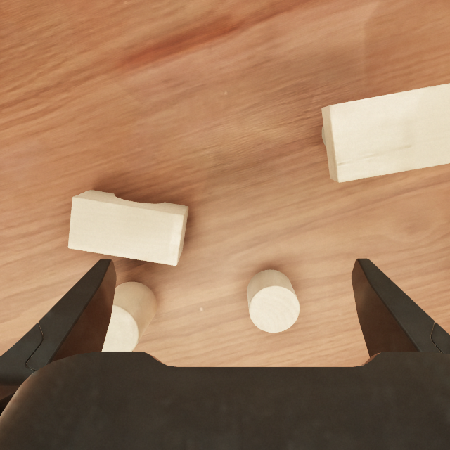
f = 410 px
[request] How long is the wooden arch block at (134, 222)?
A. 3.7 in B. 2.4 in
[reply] B. 2.4 in
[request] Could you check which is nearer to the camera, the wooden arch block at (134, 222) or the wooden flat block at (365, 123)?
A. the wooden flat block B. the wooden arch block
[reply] A. the wooden flat block
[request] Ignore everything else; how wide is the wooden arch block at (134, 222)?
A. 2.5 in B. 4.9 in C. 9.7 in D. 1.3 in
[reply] D. 1.3 in
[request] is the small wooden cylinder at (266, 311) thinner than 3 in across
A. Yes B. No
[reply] A. Yes
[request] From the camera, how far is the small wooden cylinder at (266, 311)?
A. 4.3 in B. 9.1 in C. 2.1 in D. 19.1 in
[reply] B. 9.1 in
